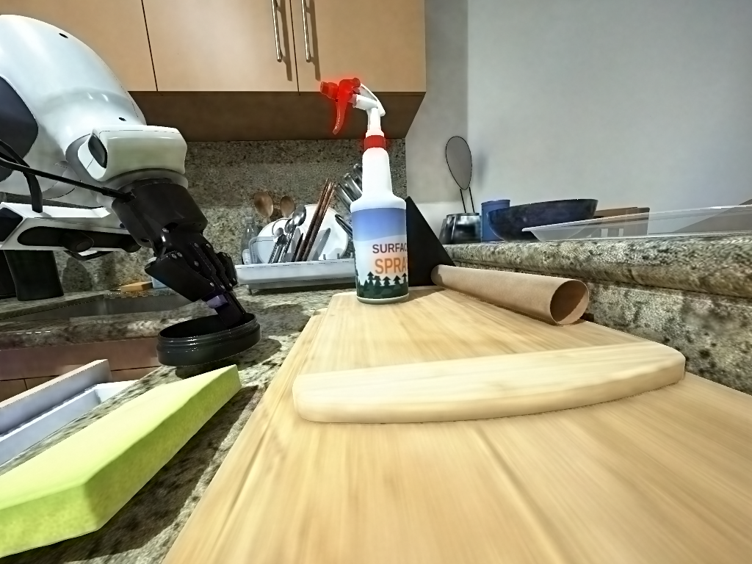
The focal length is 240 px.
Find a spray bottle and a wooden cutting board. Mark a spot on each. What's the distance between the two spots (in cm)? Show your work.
Spray bottle: pixel (371, 252), depth ≈ 34.0 cm
Wooden cutting board: pixel (421, 338), depth ≈ 22.1 cm
Difference in the image plane ≈ 10.7 cm
Depth difference = 34.0 - 22.1 = 11.9 cm
Total distance = sqrt(difference in the image plane^2 + depth difference^2) = sqrt(10.7^2 + 11.9^2) = 16.0 cm
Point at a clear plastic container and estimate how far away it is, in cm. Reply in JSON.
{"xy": [735, 219], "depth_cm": 19.3}
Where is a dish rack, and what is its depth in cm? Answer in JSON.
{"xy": [321, 273], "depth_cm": 67.0}
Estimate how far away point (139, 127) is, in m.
0.220
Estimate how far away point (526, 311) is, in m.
0.259
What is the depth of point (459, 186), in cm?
108.5
